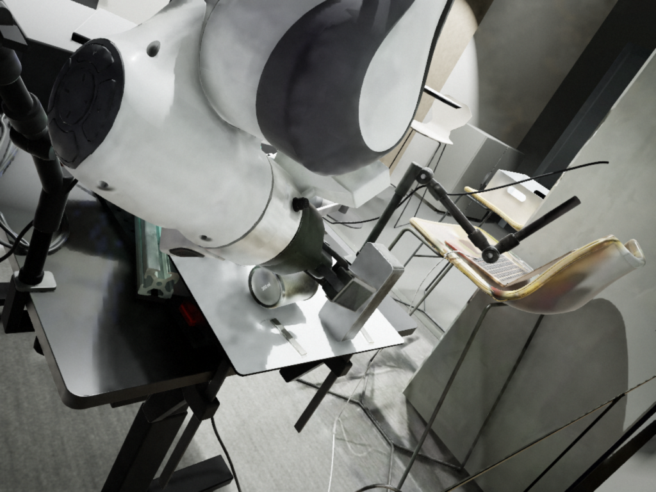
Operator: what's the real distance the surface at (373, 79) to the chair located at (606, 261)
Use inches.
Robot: 44.7 inches.
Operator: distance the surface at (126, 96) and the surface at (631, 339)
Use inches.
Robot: 63.5 inches.
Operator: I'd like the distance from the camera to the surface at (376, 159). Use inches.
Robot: 11.1 inches.
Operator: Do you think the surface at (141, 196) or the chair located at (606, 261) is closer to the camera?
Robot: The surface at (141, 196).
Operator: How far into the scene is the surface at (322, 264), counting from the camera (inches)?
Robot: 17.8 inches.
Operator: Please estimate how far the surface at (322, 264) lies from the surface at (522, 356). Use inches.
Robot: 55.3 inches.
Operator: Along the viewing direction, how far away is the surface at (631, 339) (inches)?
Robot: 57.1 inches.
